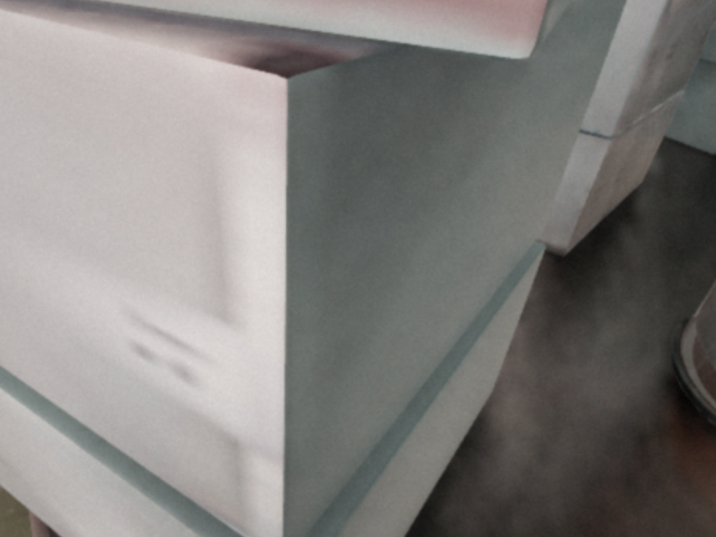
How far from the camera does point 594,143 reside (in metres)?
0.286

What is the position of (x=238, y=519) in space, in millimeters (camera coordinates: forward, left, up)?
(69, 18, -38)

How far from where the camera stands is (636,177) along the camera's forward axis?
0.400 m

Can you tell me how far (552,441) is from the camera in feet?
0.604

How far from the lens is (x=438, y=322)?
9.6 cm

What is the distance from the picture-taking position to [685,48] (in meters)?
0.340

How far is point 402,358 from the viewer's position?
0.276 feet

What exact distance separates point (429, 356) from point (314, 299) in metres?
0.055

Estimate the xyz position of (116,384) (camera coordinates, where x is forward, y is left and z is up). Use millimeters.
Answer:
(71, 36, -18)

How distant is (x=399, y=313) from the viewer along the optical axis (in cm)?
7.4

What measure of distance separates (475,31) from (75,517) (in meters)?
0.129

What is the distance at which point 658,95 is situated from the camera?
0.333m

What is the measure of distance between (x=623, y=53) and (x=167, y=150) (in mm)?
270

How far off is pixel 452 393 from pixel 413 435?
25 millimetres

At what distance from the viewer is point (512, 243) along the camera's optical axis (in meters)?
0.134

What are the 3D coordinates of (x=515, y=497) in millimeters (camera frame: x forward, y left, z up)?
(160, -51, -78)
